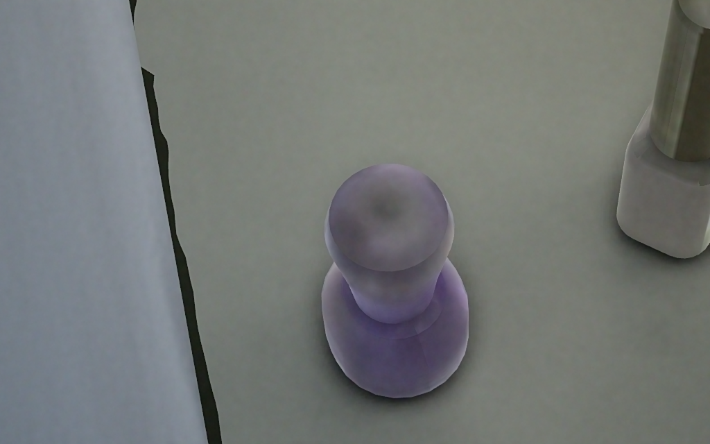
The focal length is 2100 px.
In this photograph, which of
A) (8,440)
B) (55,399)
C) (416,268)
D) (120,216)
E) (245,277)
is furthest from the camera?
(245,277)

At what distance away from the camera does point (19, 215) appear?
189mm

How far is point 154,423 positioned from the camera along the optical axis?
0.307 metres

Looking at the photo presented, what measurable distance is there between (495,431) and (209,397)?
0.207 feet

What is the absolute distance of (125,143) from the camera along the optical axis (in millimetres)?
373

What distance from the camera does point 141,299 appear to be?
33.1 cm

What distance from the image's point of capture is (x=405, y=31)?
497 millimetres

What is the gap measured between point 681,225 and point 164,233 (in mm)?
111

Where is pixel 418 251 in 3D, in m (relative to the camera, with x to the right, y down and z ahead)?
(0.012, 0.006, 0.405)

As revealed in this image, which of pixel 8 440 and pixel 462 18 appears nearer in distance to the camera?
pixel 8 440

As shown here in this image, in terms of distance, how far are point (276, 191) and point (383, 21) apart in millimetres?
51

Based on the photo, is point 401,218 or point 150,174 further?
point 150,174

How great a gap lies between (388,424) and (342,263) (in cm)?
5.9

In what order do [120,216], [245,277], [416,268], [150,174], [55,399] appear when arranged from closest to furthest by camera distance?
[55,399] → [120,216] → [416,268] → [150,174] → [245,277]

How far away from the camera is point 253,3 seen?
0.502 metres

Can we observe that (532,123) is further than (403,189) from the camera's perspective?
Yes

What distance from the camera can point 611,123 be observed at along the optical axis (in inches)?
19.05

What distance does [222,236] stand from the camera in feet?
1.563

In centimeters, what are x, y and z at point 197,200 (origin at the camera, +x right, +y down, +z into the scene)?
(-3.6, -0.5, 48.0)

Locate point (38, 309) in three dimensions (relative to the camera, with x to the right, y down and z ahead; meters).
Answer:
(-0.029, 0.008, 0.189)

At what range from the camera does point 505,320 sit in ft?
1.523

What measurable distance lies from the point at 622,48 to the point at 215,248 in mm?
107
